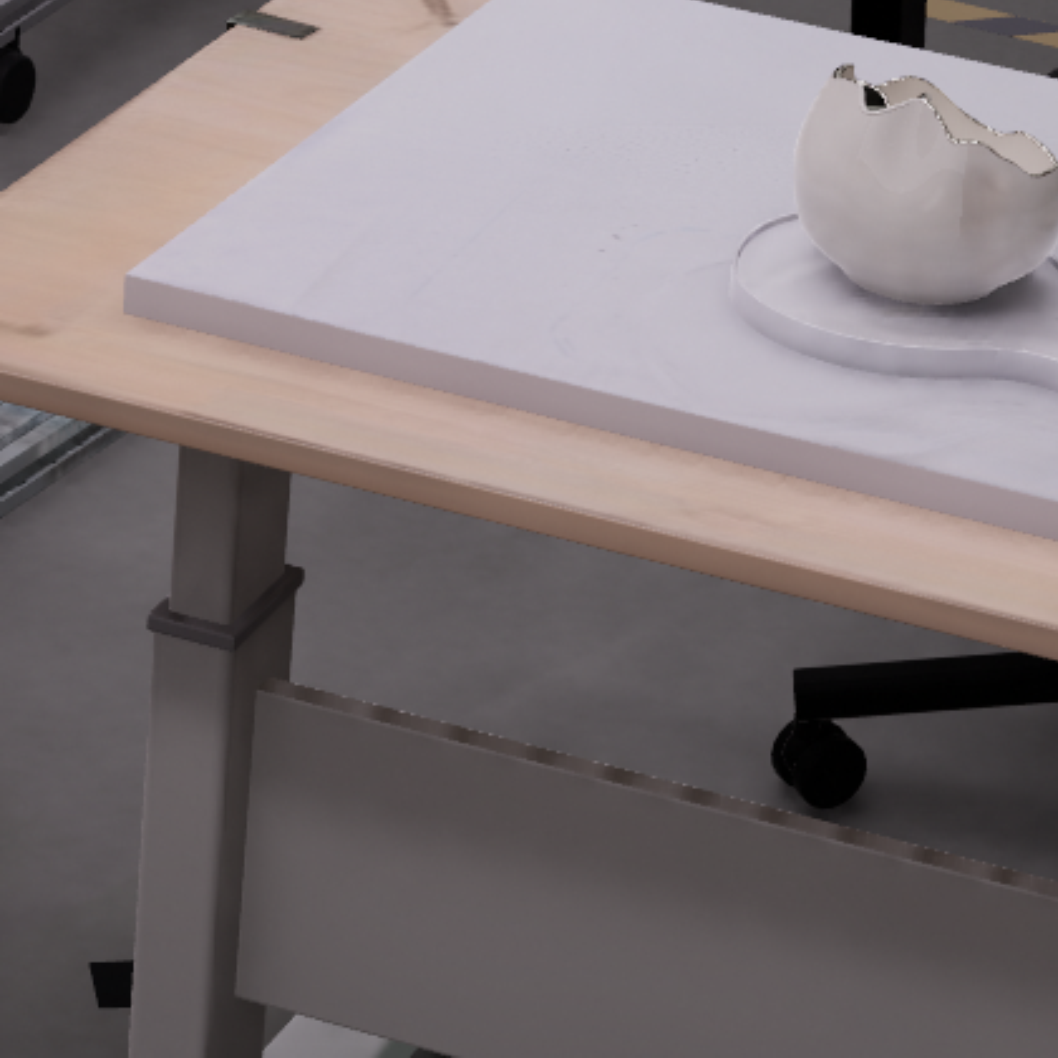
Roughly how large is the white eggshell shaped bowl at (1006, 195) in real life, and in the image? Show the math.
Real size ≈ 13.2 cm
Edge pixels: (799, 133), (1042, 261)
Size in pixels = √((1042 − 799)² + (261 − 133)²) = 275 px
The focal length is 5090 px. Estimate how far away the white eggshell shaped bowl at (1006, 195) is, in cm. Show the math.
Distance = focal length × real size / size in pixels = 5090 × 13.2 / 275 = 244.3 cm
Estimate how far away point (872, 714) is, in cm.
325.4
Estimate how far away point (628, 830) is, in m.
2.501
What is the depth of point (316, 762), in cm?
254.3
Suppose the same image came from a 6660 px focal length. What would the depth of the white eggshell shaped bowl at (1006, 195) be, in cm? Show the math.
Distance = focal length × real size / size in pixels = 6660 × 13.2 / 275 = 319.7 cm
